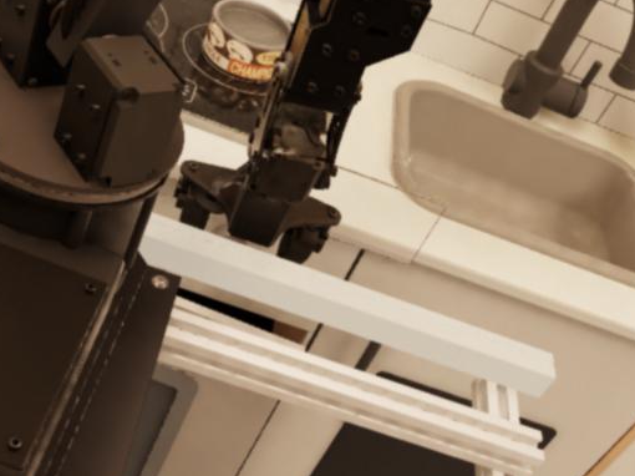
What's the spatial distance between the spot at (x=309, y=431) and the spot at (x=128, y=122)?
[A] 98.9 centimeters
[B] 377.8 centimeters
[C] 50.6 centimeters
[D] 193.3 centimeters
=> [C]
Please tell me the depth of the spot at (x=263, y=10) as seen from the camera.
[A] 37.8 centimeters
[B] 75.6 centimeters
[C] 26.7 centimeters
[D] 53.4 centimeters
=> [B]
Could you estimate how far the spot at (x=122, y=23) is from the camera?
[A] 171.1 centimeters
[B] 17.3 centimeters
[C] 79.7 centimeters
[D] 37.1 centimeters
=> [D]
I'd like the distance from the camera to the spot at (x=289, y=451).
[A] 54.9 centimeters
[B] 83.0 centimeters
=> [B]
I want to know how far the spot at (x=309, y=431) is from the camera.
[A] 142.0 centimeters
[B] 81.0 centimeters
[C] 249.0 centimeters
=> [B]
So how far away from us is the spot at (x=198, y=176) in this picture?
[A] 57.1 centimeters
[B] 33.4 centimeters
=> [A]
what is distance of the spot at (x=141, y=471) to the camera
[A] 83.4 centimeters
[B] 35.6 centimeters
[C] 54.5 centimeters
=> [A]
I want to know how far the spot at (x=128, y=122) is from the camera.
[A] 20.5 centimeters
[B] 35.2 centimeters
[C] 6.9 centimeters
[D] 11.9 centimeters
=> [B]
